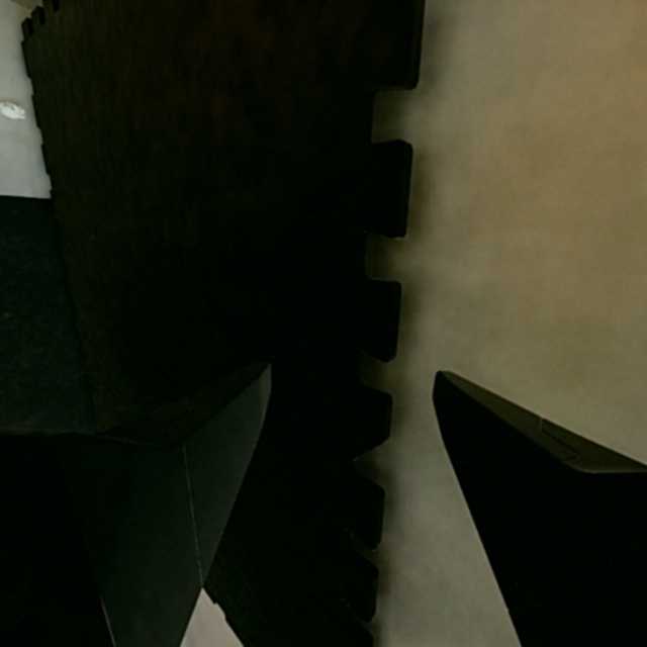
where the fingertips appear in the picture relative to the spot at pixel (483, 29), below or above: below
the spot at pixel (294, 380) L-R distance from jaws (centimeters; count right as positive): -3.1
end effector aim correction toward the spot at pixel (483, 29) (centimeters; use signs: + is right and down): (5.2, -12.1)
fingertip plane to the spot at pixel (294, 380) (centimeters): 8.3
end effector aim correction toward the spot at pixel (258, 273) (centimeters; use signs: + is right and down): (-5.6, -1.5)
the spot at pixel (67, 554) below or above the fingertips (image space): below
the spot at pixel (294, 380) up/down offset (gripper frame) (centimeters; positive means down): 4.7
